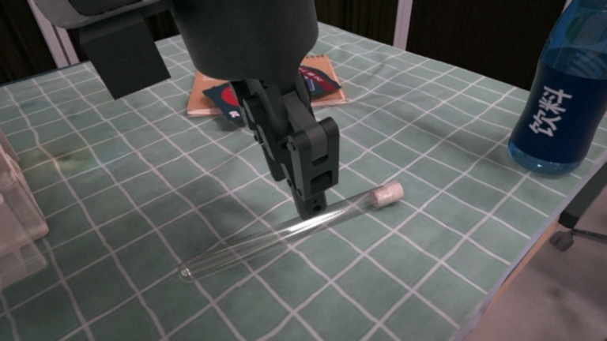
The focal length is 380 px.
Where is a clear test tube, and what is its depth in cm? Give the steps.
Location: (350, 208)
Edges: (178, 274), (388, 191)
Span in the image = sqrt((388 - 178)**2 + (274 - 191)**2) = 226 px
True span ~ 19.5 cm
Distance = focal length * true span / span in the image = 380 * 19.5 / 226 = 32.8 cm
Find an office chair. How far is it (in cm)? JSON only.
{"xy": [556, 241], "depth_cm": 122.9}
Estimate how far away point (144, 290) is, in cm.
30.1
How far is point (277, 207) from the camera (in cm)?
36.7
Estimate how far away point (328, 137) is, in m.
0.196
